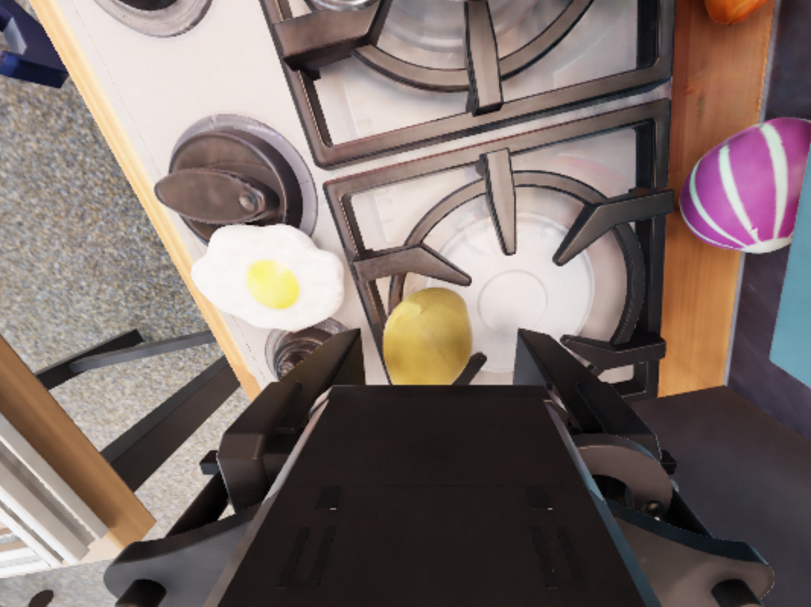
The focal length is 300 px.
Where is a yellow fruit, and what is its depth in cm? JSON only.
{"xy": [429, 340], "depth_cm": 9.7}
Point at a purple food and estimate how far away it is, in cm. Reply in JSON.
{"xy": [763, 207], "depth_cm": 10.2}
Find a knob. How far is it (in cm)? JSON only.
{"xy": [251, 190], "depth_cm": 10.3}
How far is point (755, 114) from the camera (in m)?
0.128
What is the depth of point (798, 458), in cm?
13.1
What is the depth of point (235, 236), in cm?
11.0
